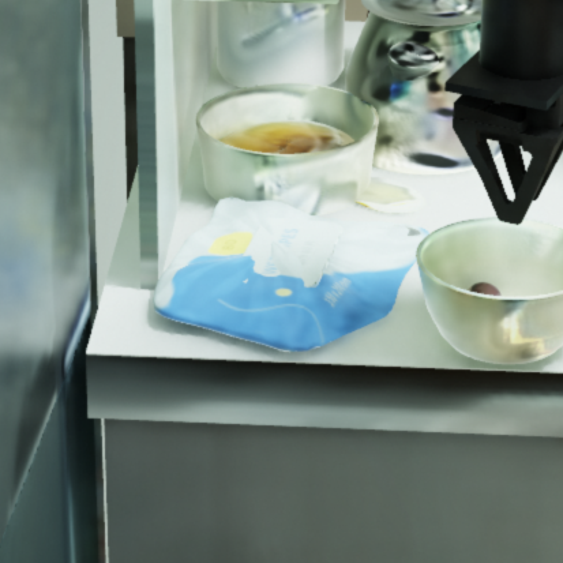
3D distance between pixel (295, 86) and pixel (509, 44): 0.4 metres
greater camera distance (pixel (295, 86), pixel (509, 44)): pixel (295, 86)
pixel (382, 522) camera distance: 1.7 metres
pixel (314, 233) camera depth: 1.8 metres
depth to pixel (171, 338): 1.7 metres
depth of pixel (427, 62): 1.9 metres
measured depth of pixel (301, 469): 1.7 metres
